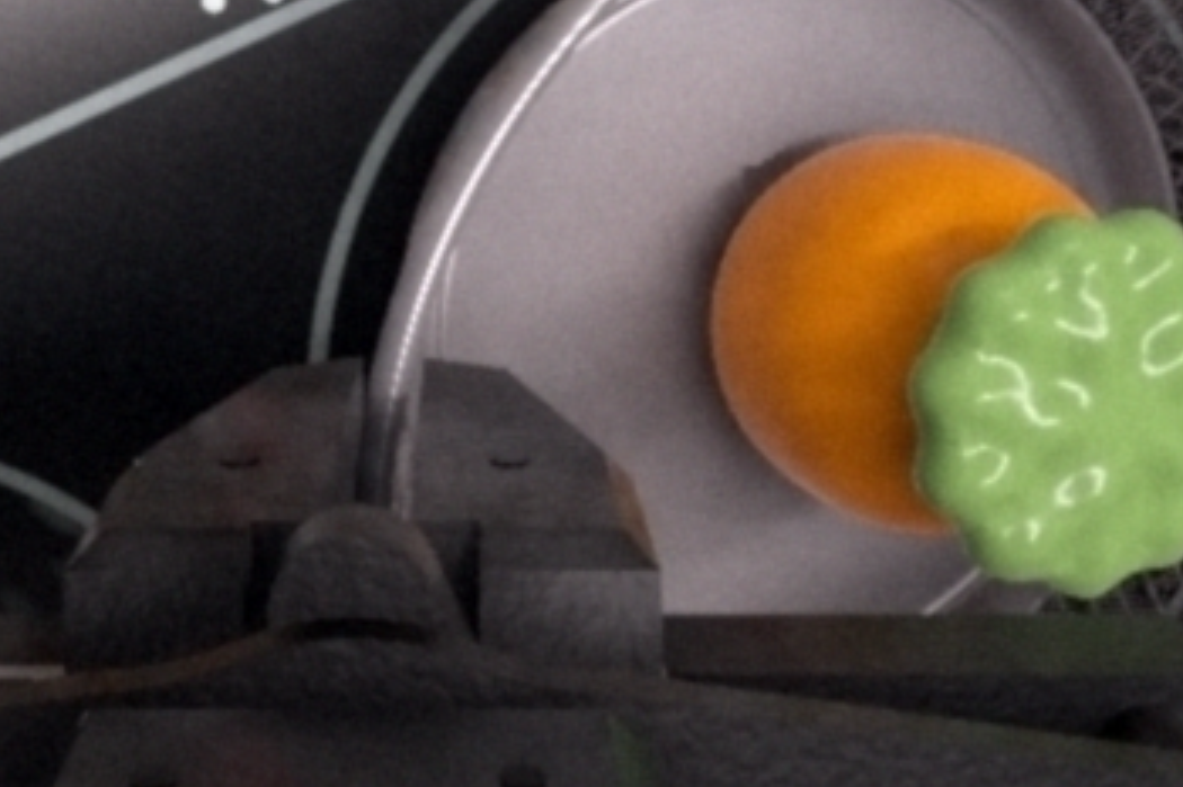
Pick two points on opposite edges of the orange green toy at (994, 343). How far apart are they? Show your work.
Real span: about 3.7 cm
Endpoints: (921, 533), (1057, 180)
Span in the image = sqrt((1057 - 921)^2 + (533 - 180)^2) = 378 px
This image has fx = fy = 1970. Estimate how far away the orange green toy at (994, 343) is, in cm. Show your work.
Depth = focal length * real span / span in the image = 1970 * 3.7 / 378 = 19.3 cm
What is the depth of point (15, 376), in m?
0.194
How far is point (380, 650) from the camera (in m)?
0.095
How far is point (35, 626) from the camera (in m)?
0.122
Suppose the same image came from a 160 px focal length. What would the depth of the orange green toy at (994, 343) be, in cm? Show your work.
Depth = focal length * real span / span in the image = 160 * 3.7 / 378 = 1.6 cm
